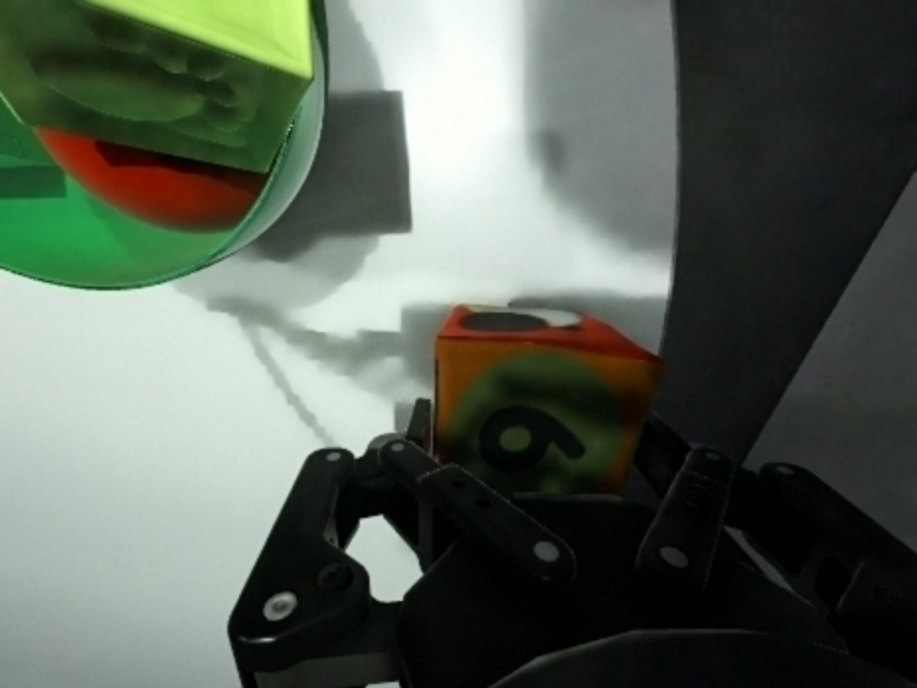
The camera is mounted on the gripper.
[request] For alignment with pixel 137,410, would you move the gripper left or right?
[reply] Left
[request] left/right distance from the fingertips to pixel 417,139
[reply] Left 2.0 in
[request] Move the jaws to point at pixel 103,568: how far each way?
[reply] Left 11.7 in; down 6.1 in
[request] Work out how far pixel 103,568 is from the camera's viewpoint.
[reply] 10.7 in
[request] How much more must the gripper move forward for its fingers to be level with pixel 137,410?
[reply] 1.6 in
[request] Quick check: fingertips to pixel 417,139, along the approach axis, how far?
[reply] 1.6 in
[request] I want to point straight at pixel 417,139. In my camera view, up or down?
[reply] Up
